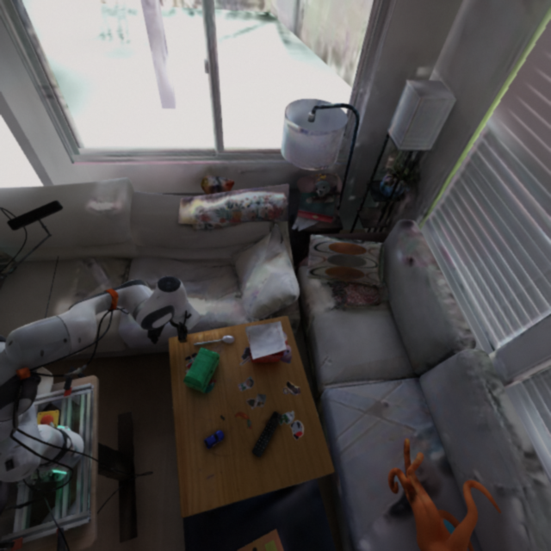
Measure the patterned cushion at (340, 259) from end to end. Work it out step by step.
Actual span ≈ 49.1 cm
Edge pixels: (308, 256), (383, 263)
Apparent span = sqrt((383 - 308)^2 + (263 - 256)^2) = 75 px
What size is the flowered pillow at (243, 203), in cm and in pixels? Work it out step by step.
Actual span ≈ 70.3 cm
Edge pixels: (180, 206), (288, 202)
Apparent span = sqrt((288 - 180)^2 + (206 - 202)^2) = 108 px
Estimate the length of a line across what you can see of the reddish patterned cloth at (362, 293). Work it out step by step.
Actual span ≈ 38.0 cm
Edge pixels: (330, 296), (388, 291)
Apparent span = sqrt((388 - 330)^2 + (296 - 291)^2) = 58 px
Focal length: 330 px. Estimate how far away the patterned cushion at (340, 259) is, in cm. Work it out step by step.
Depth = focal length * actual span / apparent span = 330 * 49.1 / 75 = 216.0 cm
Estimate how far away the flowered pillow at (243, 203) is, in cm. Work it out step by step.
Depth = focal length * actual span / apparent span = 330 * 70.3 / 108 = 214.8 cm
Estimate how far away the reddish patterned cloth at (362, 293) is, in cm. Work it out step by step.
Depth = focal length * actual span / apparent span = 330 * 38.0 / 58 = 216.2 cm
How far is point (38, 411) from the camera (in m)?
1.359
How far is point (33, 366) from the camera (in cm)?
78.3
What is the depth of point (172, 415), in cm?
204.3
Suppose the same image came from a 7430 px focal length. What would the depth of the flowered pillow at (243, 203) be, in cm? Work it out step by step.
Depth = focal length * actual span / apparent span = 7430 * 70.3 / 108 = 4836.4 cm
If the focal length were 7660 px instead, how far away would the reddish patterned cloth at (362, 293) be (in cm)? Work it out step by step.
Depth = focal length * actual span / apparent span = 7660 * 38.0 / 58 = 5018.6 cm
